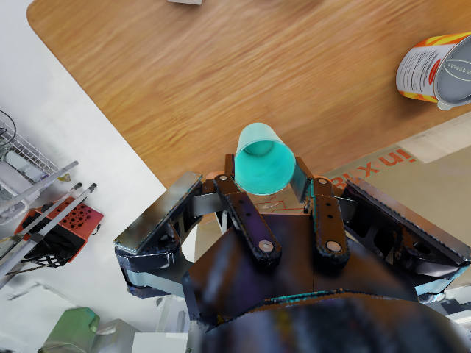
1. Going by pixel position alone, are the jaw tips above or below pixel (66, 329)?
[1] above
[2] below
1
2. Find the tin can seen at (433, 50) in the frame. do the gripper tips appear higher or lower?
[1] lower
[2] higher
1
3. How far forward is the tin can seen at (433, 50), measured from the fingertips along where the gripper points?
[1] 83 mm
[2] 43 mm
1
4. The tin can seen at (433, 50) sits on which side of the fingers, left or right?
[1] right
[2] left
1
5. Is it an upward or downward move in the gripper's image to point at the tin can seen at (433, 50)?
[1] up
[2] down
1
